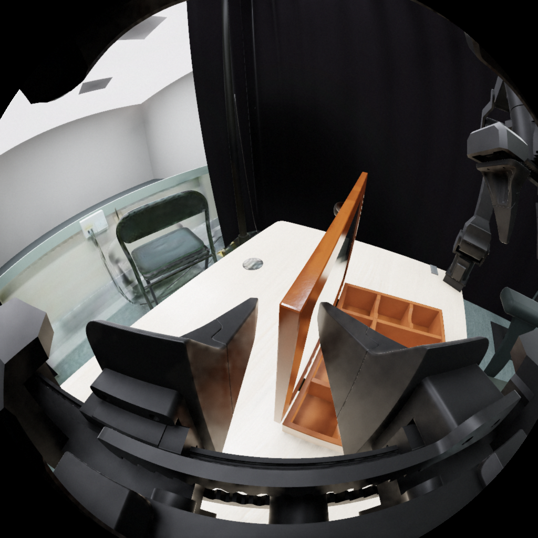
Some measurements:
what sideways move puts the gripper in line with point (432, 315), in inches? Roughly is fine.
11 inches to the right
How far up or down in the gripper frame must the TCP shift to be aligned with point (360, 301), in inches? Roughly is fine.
5 inches down
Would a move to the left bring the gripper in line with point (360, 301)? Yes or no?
no
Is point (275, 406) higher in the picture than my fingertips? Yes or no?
no
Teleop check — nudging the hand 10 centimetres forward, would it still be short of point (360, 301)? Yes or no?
yes
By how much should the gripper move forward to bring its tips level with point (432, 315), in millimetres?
170 millimetres
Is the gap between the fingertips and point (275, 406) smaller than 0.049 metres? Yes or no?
no
